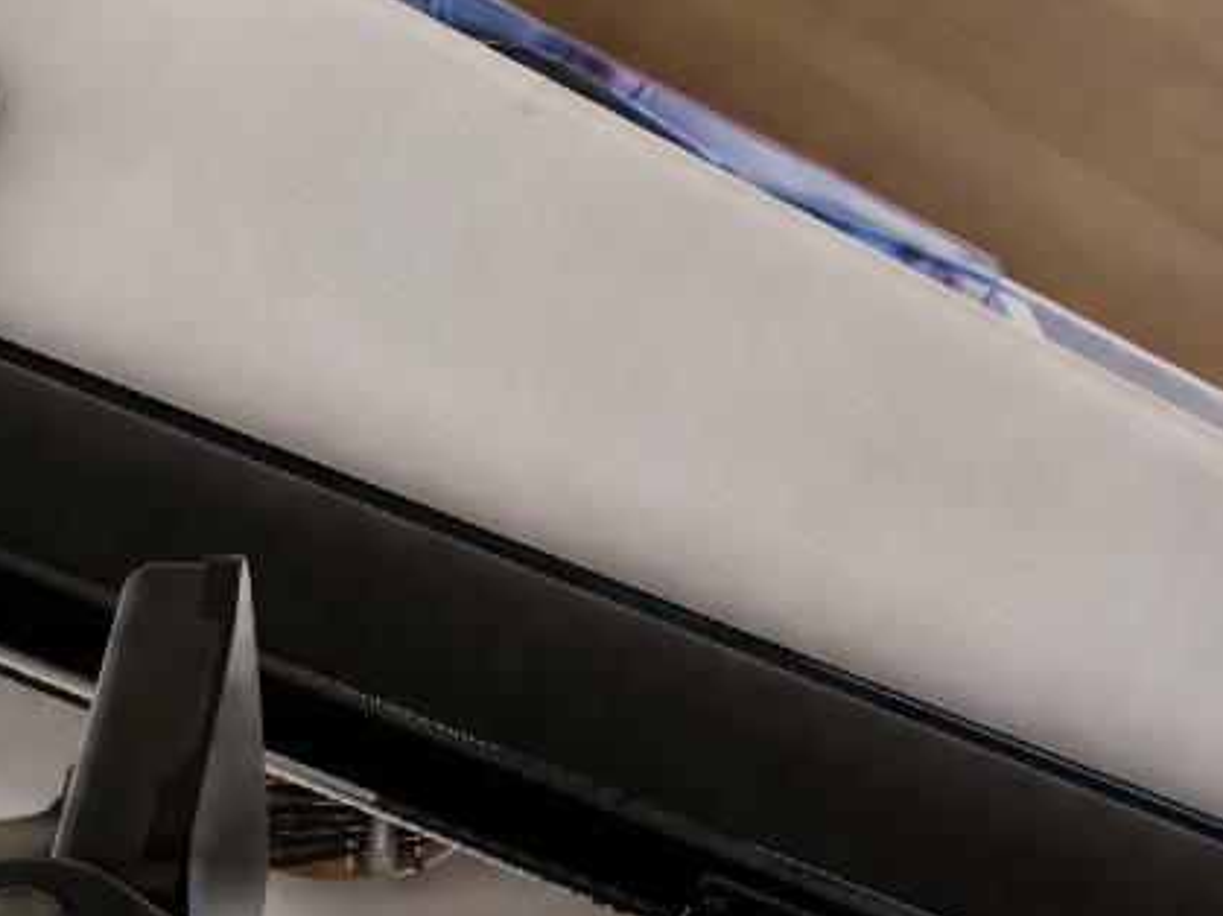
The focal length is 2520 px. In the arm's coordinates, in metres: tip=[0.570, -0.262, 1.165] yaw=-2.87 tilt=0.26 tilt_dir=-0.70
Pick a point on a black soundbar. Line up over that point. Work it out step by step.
Black soundbar: pixel (789, 850)
Spot straight below the gripper: (846, 58)
Gap right in the picture ≈ -0.018 m
Gap up in the picture ≈ -0.156 m
Picture right, in the arm's axes = (cos(yaw), sin(yaw)) = (cos(-2.87), sin(-2.87)) = (-0.963, -0.268)
Picture up, in the arm's axes = (-sin(yaw), cos(yaw)) = (0.268, -0.963)
Move = gap right × picture right + gap up × picture up = -0.018 × (-0.963, -0.268) + (-0.156) × (0.268, -0.963) = (-0.024, 0.155) m
New position = tip + move = (0.570, -0.262) + (-0.024, 0.155) = (0.546, -0.107) m
Length of the move = √((-0.024)² + 0.155²) = 0.157 m
Lined up already (within 0.02 m)? 0.157 ≥ 0.02, so no
